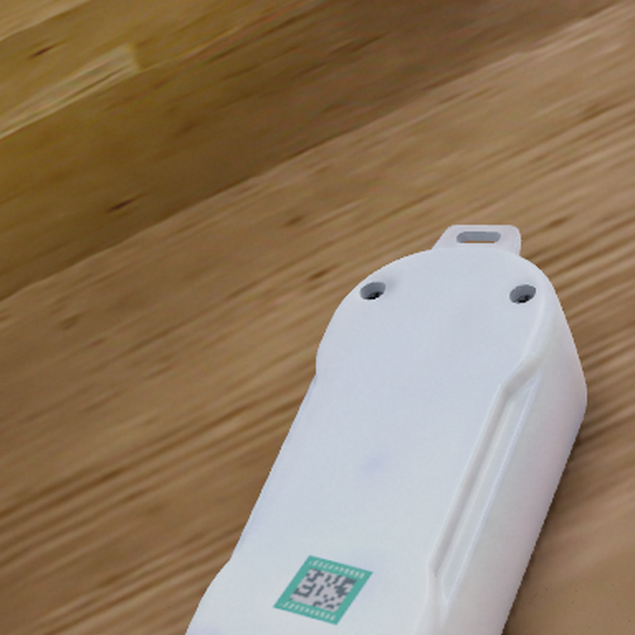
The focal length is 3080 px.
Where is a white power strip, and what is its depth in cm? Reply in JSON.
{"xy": [488, 437], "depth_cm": 62.7}
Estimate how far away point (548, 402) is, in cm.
64.3
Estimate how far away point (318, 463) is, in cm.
63.4
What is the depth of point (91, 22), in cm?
84.2
